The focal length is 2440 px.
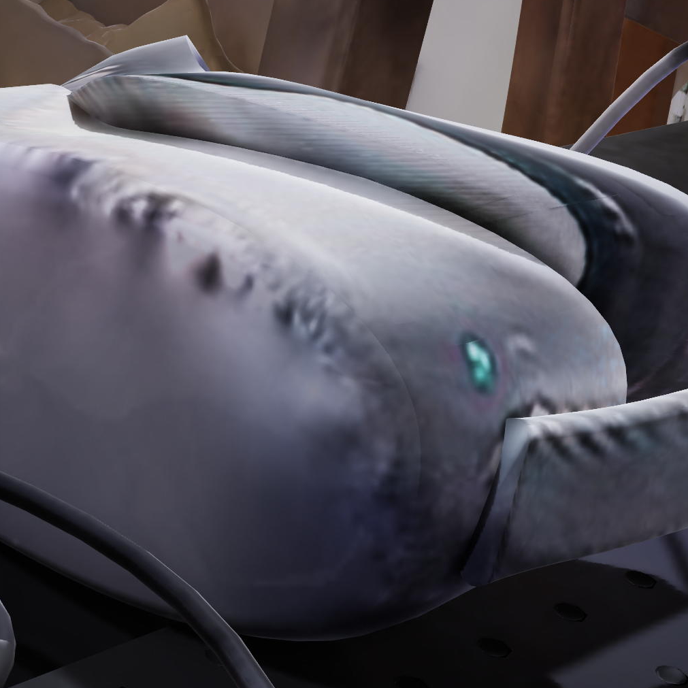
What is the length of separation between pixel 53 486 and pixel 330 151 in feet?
0.263

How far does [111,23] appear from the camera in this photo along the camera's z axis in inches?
106.58

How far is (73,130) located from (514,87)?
630 mm

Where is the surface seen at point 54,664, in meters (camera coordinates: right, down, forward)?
(-0.054, 0.060, 0.456)

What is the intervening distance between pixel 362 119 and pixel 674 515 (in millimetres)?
94

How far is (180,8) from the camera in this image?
2432 mm

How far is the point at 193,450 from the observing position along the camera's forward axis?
0.427m

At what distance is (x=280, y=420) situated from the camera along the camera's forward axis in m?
0.417

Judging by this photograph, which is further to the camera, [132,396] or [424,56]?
[424,56]

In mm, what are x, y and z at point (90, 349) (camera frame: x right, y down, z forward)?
(-45, 1, 439)

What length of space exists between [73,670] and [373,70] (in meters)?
0.884

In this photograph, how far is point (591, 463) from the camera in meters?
0.434

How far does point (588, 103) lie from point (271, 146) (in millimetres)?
653

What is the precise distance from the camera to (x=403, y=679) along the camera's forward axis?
45.4 cm

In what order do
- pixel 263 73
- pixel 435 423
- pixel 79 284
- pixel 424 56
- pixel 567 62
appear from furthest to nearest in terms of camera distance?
pixel 424 56
pixel 263 73
pixel 567 62
pixel 79 284
pixel 435 423

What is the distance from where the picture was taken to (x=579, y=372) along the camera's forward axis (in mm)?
437

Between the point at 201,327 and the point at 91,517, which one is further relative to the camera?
the point at 201,327

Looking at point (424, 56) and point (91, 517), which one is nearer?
point (91, 517)

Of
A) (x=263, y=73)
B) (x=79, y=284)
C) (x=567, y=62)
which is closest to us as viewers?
(x=79, y=284)

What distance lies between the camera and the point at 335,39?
1.271 m

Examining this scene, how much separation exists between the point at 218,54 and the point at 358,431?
6.788 ft

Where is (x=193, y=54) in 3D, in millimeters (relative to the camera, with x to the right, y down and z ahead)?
(-34, -66, 555)

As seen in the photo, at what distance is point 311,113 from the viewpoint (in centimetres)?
44.3
